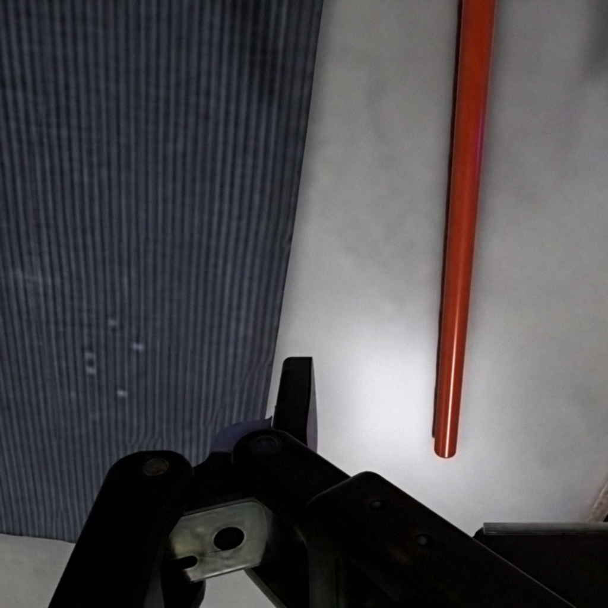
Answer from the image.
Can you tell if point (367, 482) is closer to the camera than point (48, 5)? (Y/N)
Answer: Y.
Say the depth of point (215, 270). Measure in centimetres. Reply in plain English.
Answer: It's 21.5 centimeters away.
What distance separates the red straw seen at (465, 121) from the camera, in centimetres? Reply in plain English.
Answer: Its depth is about 18.0 centimeters.
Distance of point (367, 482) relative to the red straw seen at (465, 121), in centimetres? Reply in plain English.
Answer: Roughly 12.2 centimeters.
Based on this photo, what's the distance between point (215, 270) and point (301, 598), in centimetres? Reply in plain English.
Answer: 12.6 centimeters or so.
